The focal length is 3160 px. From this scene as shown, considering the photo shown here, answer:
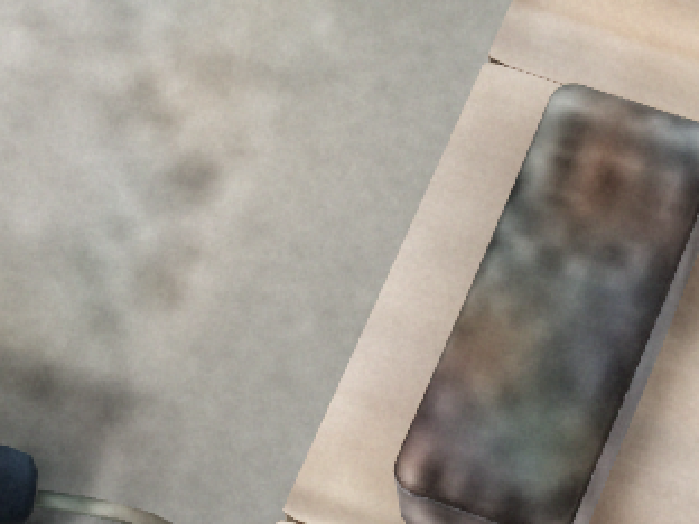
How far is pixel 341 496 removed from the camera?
874mm

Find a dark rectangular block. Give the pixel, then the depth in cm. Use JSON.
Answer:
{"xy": [514, 379], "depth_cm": 85.0}

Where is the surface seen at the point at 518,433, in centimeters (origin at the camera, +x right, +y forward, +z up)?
(4.5, 84.3, -4.6)

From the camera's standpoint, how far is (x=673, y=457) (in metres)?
0.87

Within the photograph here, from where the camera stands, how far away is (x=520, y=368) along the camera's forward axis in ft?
2.79

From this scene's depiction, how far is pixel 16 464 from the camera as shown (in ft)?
4.11

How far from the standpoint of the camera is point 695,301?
892mm

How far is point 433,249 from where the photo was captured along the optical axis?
905mm

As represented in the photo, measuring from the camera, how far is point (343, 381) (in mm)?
889

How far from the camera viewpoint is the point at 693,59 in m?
0.93

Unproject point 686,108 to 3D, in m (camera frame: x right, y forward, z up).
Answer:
(0.098, 0.919, 0.045)
